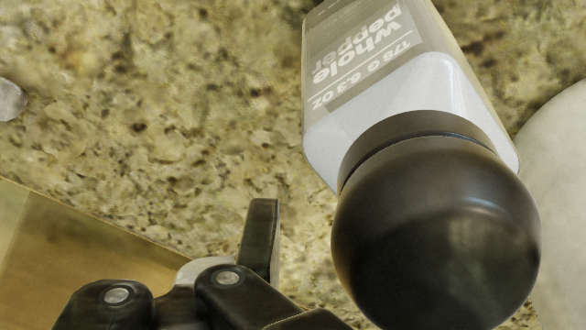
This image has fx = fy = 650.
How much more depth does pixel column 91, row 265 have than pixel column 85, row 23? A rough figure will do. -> 18 cm.
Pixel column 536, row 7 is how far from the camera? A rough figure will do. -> 29 cm.
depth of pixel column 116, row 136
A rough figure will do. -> 33 cm.
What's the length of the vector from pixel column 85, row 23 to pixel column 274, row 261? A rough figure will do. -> 21 cm.
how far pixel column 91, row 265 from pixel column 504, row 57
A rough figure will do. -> 33 cm.
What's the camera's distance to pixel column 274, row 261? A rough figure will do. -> 14 cm.
